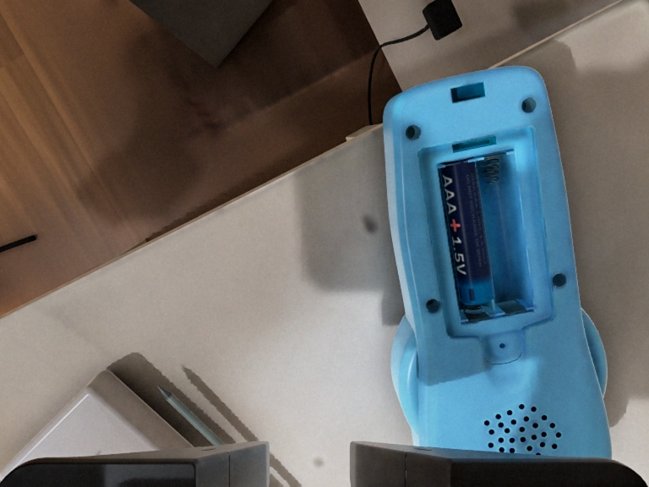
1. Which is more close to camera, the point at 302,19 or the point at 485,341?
The point at 485,341 is nearer.
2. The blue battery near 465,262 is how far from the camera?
Maybe 0.177 m.
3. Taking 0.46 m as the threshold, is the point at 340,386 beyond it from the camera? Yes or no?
no
